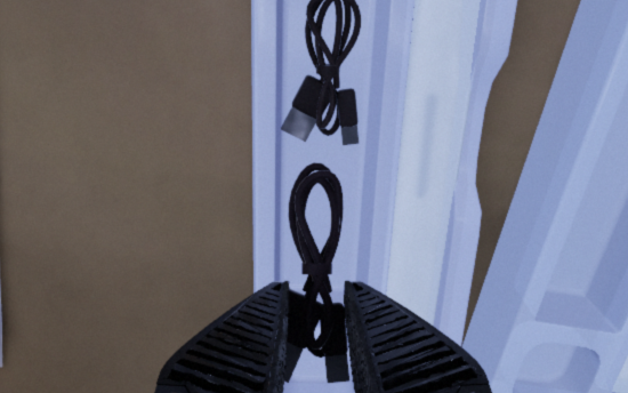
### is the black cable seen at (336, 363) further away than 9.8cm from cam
Yes.

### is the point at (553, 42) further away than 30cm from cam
No.

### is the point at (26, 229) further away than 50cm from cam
No.

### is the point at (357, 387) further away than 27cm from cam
No.

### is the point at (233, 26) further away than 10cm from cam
Yes.

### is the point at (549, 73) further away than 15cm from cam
Yes.

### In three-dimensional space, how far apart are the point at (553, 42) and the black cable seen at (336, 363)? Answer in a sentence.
Going straight from the point at (553, 42) to the black cable seen at (336, 363) covers 16.1cm.

